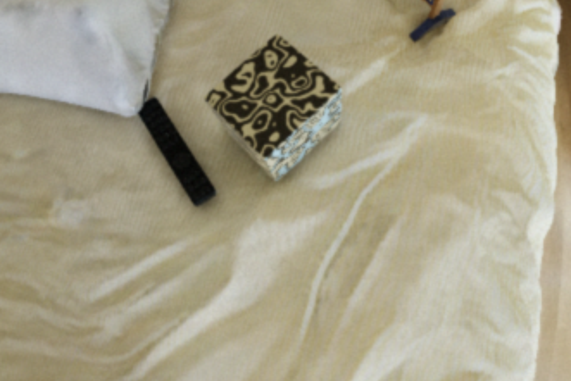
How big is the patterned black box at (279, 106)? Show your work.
Physical size ~ 15.2 cm
Endpoints: (239, 63), (316, 144)
Size in pixels = sqrt((316 - 239)**2 + (144 - 63)**2) = 112 px
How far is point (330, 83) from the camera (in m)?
0.52
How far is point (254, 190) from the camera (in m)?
0.60
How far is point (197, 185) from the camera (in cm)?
58.5
